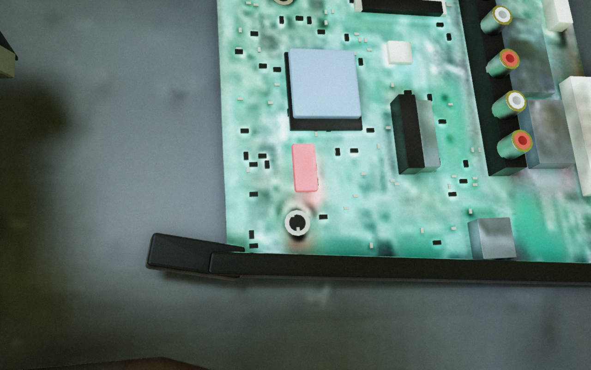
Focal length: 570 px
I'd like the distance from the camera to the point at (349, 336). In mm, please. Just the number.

202

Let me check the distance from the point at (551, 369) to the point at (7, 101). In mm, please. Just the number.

220

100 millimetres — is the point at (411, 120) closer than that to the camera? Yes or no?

No.

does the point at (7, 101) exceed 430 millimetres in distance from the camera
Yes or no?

No.

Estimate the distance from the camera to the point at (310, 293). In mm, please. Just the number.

204

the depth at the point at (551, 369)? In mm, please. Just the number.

208

